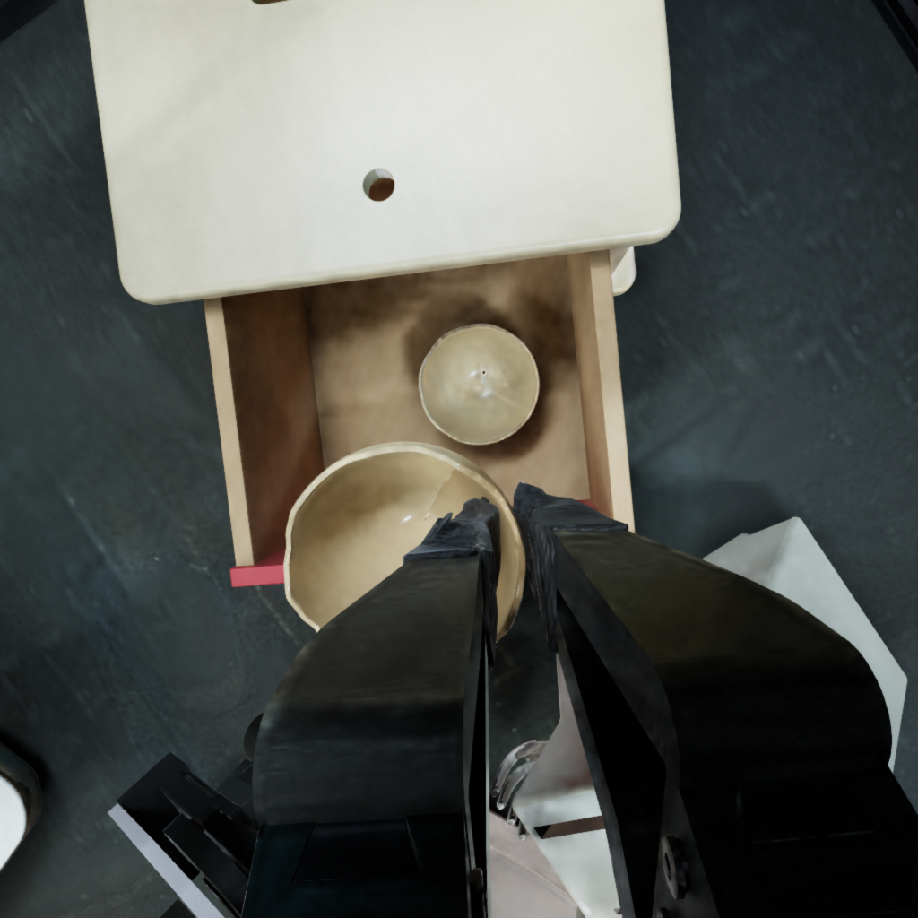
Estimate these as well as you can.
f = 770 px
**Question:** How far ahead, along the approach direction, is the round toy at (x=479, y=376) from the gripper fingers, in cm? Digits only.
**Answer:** 14.8

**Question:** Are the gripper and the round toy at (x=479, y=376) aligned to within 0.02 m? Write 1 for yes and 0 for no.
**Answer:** 0

